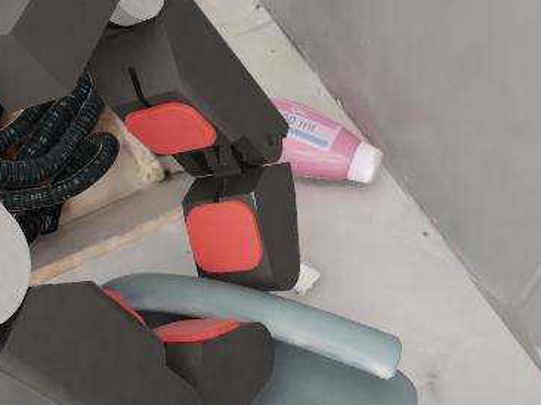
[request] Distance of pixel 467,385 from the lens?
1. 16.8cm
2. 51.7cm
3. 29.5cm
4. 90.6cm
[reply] 2
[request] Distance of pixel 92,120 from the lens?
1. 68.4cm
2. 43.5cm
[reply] 1
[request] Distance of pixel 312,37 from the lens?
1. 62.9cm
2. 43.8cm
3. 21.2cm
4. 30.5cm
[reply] 1
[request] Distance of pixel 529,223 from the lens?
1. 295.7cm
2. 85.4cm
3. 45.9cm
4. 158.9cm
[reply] 3
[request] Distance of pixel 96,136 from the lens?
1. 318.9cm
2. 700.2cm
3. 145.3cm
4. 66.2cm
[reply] 4
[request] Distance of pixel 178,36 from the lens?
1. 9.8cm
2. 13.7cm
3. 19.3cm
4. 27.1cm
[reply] 4
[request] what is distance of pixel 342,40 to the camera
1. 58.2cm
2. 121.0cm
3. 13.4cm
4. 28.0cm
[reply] 1
